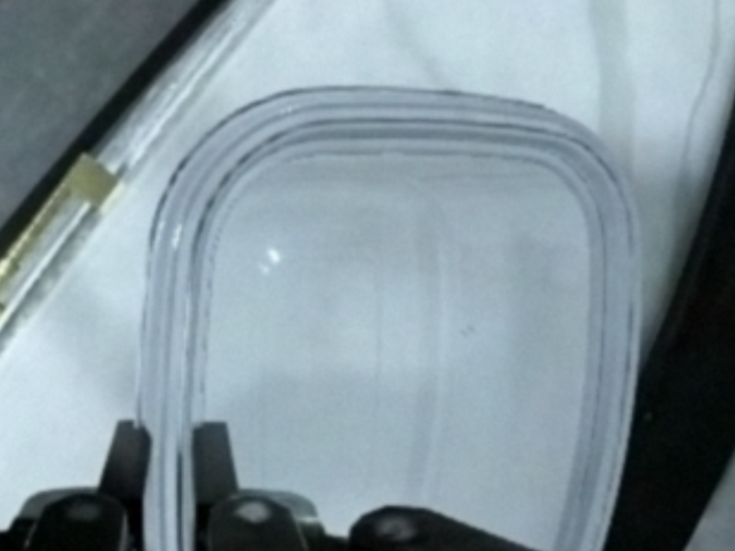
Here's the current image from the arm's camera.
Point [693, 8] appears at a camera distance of 0.26 meters.
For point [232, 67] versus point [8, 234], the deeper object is point [8, 234].
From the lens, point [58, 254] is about 0.33 meters away.
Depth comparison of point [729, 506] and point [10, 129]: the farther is point [10, 129].
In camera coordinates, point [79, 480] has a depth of 0.18 meters.
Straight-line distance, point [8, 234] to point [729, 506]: 1.05 meters.
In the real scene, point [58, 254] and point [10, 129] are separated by 0.77 meters, point to point.
